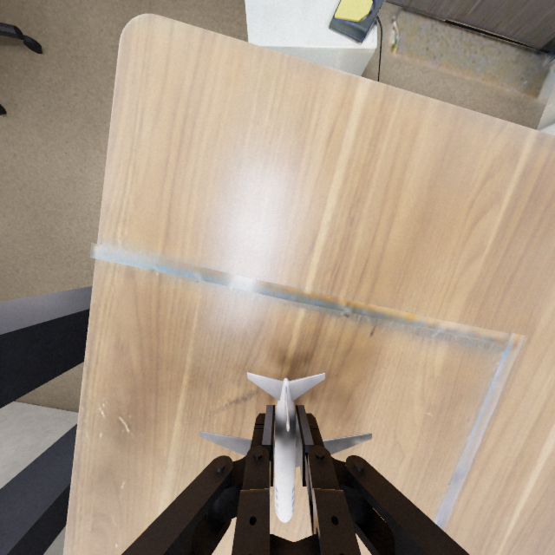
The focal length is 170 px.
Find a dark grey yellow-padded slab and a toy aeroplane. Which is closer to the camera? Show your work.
Dark grey yellow-padded slab: at (353, 29), depth ≈ 62.7 cm
Toy aeroplane: at (281, 460), depth ≈ 12.8 cm
Compare the depths: 12.8 < 62.7
Answer: toy aeroplane
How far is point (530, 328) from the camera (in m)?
0.196
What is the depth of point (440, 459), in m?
0.216
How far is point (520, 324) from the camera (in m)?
0.195
